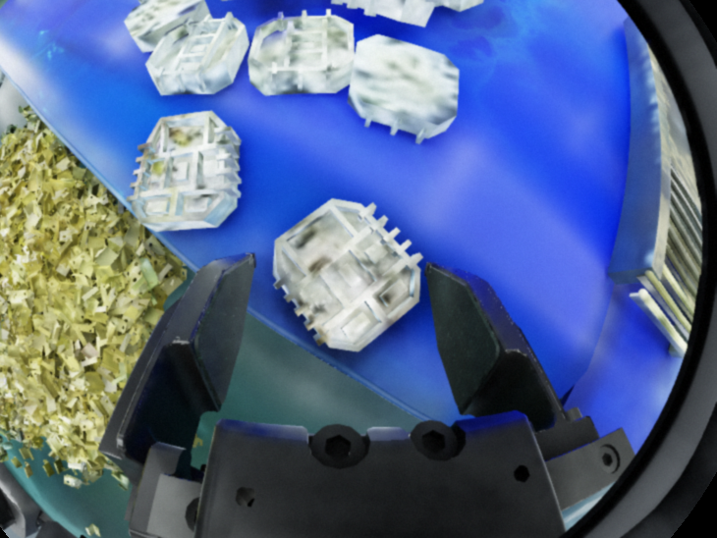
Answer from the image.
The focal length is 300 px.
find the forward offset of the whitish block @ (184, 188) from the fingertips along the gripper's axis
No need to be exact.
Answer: 1 centimeter.
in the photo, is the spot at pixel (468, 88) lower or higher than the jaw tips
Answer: The spot at pixel (468, 88) is higher in the photo.
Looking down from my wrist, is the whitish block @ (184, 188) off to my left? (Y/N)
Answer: Y.
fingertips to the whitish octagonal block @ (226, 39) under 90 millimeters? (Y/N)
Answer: N.
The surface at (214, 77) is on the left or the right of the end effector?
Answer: Left.
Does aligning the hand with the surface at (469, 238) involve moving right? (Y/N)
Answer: Y.
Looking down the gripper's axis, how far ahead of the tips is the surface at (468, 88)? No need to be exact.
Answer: 6 centimeters.
